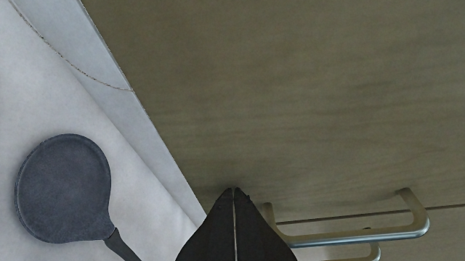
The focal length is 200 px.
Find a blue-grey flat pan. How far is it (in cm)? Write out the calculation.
Location: (56, 177)
Endpoints: (21, 223), (110, 194)
Apparent size = √((110 - 21)² + (223 - 194)²) = 94 px
True size ≈ 18.3 cm
Depth = focal length × true size / apparent size = 200 × 18.3 / 94 = 38.9 cm
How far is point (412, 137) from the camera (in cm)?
10.7
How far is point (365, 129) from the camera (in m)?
0.101
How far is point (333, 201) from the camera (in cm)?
15.6
